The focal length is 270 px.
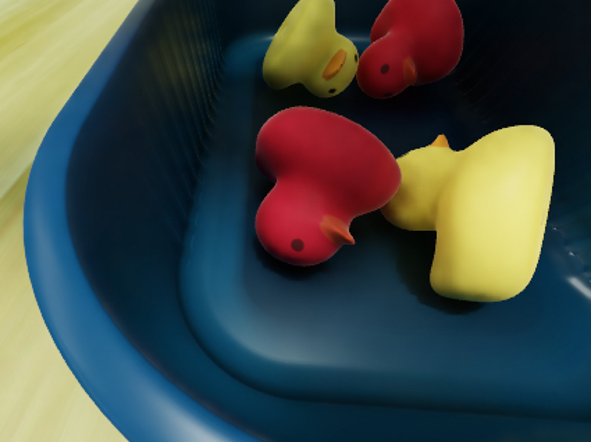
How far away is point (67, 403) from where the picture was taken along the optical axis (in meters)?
0.061

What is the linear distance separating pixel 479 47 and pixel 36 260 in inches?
8.37

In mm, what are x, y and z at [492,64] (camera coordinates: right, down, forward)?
(91, -76, 165)

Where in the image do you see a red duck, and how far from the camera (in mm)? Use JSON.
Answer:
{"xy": [326, 188], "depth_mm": 78}

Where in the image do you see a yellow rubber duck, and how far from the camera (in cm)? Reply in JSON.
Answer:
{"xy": [306, 34], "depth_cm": 12.7}

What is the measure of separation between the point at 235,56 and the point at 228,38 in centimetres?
1.1

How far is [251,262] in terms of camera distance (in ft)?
0.310

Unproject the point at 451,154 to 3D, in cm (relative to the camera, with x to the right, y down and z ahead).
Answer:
(4.3, -1.9, 9.5)

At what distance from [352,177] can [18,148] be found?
0.504 ft

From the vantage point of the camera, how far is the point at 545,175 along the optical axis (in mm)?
77

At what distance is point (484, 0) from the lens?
0.176 meters

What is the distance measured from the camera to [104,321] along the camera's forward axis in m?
0.024

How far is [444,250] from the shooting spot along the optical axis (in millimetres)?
83

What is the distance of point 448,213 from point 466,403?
0.160 feet

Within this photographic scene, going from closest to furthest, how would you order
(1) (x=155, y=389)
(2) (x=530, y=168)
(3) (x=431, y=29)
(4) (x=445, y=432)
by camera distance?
(1) (x=155, y=389), (4) (x=445, y=432), (2) (x=530, y=168), (3) (x=431, y=29)

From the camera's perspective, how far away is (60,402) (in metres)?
0.060

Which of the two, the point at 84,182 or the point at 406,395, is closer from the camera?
the point at 84,182

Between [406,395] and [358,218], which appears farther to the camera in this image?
[358,218]

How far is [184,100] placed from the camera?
0.094 meters
